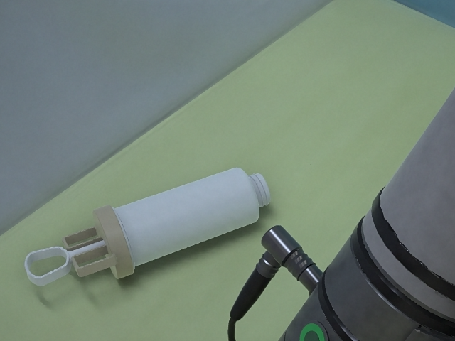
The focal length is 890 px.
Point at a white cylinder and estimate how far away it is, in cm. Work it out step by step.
Location: (201, 202)
Endpoints: (125, 237), (267, 186)
Size in pixels = √((267 − 125)² + (237 − 186)²) = 151 px
Actual size ≈ 10.9 cm
Distance from the camera = focal length × actual size / size in pixels = 890 × 10.9 / 151 = 64.2 cm
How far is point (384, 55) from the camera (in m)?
0.786
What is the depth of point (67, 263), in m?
0.601
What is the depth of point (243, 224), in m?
0.639
